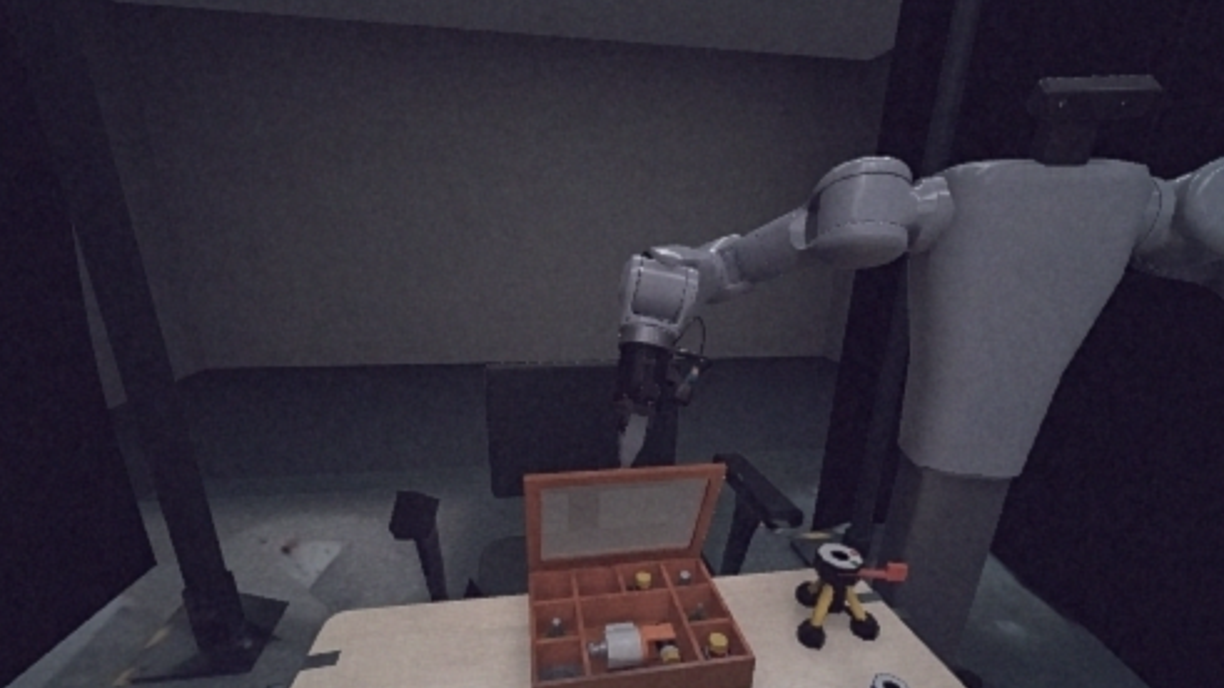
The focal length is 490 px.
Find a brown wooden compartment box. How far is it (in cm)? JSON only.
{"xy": [681, 514], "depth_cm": 68.4}
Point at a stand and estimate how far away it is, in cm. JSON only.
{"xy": [833, 559], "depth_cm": 64.7}
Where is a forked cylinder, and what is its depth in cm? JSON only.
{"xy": [614, 641], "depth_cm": 59.8}
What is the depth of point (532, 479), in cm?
59.0
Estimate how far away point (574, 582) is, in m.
0.689
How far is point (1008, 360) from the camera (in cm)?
65.0
